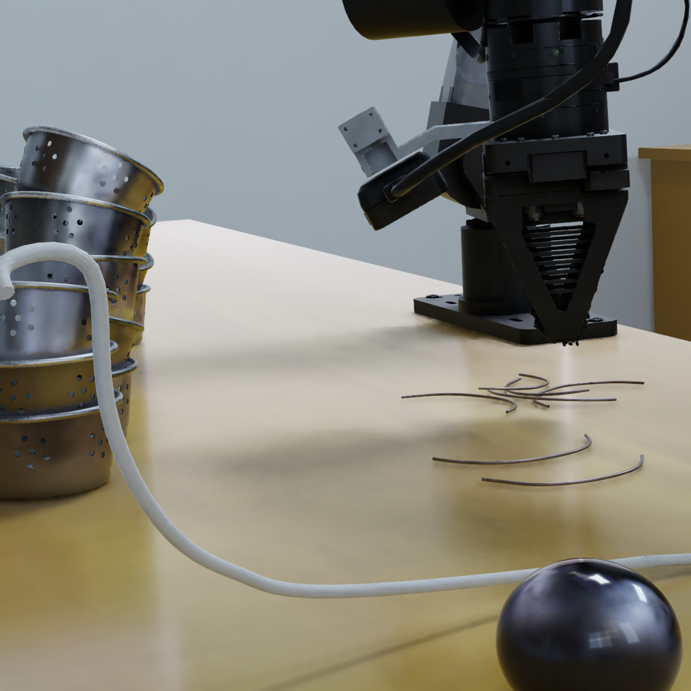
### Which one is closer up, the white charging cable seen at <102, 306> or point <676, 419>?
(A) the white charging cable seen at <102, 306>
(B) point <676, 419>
(A) the white charging cable seen at <102, 306>

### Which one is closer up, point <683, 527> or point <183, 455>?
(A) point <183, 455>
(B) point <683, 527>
(B) point <683, 527>

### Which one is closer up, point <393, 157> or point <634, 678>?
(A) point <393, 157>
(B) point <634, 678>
(B) point <634, 678>

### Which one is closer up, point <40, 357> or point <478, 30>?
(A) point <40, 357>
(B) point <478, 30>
(A) point <40, 357>

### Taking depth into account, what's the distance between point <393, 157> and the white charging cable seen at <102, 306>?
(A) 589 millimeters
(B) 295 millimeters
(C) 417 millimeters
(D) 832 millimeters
(C) 417 millimeters

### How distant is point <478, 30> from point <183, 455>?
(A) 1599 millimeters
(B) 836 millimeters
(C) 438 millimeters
(C) 438 millimeters

